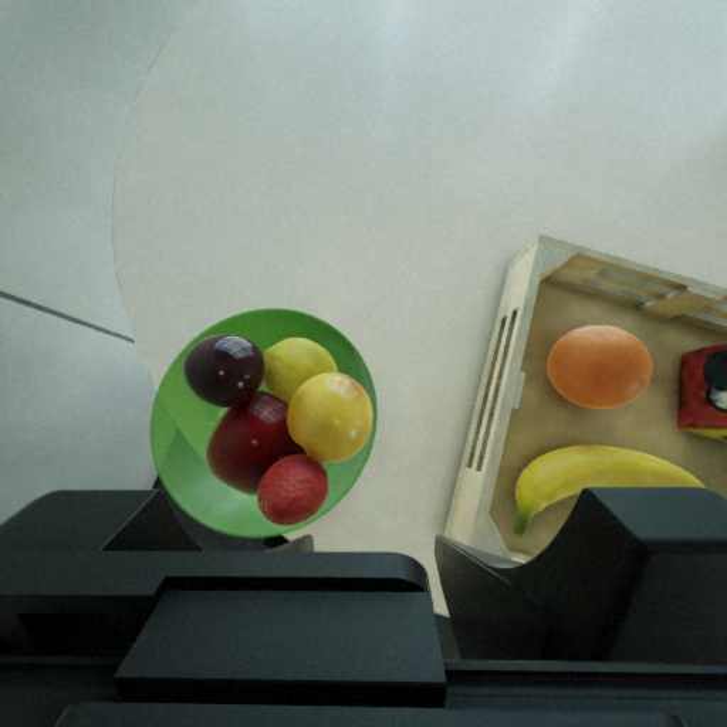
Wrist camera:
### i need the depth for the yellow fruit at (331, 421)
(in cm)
19.0 centimeters

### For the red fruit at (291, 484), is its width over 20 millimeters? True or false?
True

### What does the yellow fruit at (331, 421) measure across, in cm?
5.7 centimeters

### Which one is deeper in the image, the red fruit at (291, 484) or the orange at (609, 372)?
The orange

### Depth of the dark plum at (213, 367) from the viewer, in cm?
19.4 centimeters

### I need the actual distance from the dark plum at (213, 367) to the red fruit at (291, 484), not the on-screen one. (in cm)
8.8 centimeters

